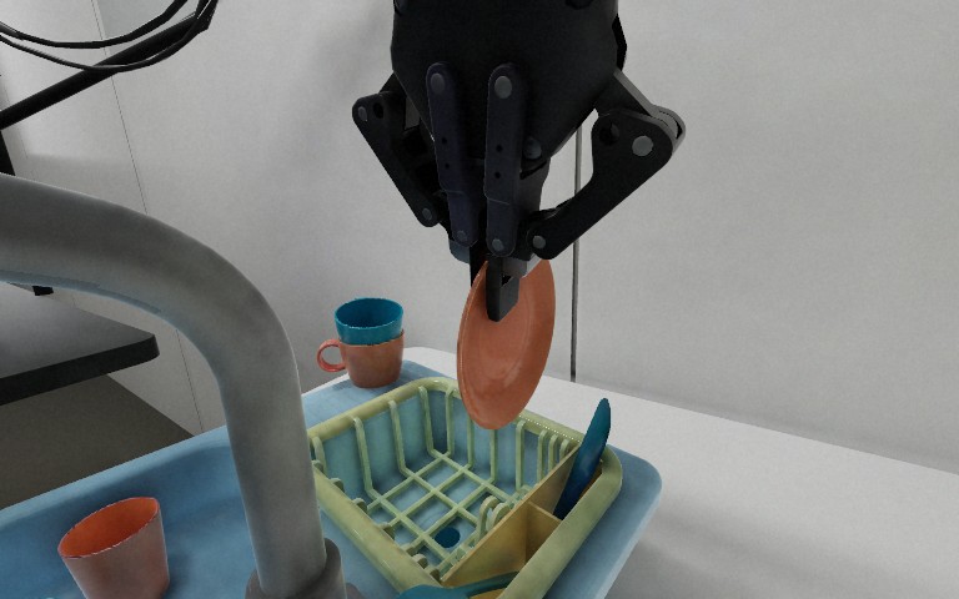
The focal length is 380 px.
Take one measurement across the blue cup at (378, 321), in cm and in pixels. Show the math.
Physical span ≈ 5.5 cm
Opposite edges: (334, 321), (403, 321)
Apparent span = 403 − 334 = 69 px
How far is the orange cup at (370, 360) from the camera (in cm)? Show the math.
Physical span ≈ 7.1 cm
Opposite edges: (321, 367), (403, 356)
Apparent span = √((403 − 321)² + (367 − 356)²) = 83 px
Depth = focal length × physical span ÷ apparent span = 380 × 7.1 ÷ 83 = 32.5 cm
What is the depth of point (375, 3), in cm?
58.9
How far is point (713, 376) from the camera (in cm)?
45.2
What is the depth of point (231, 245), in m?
1.022
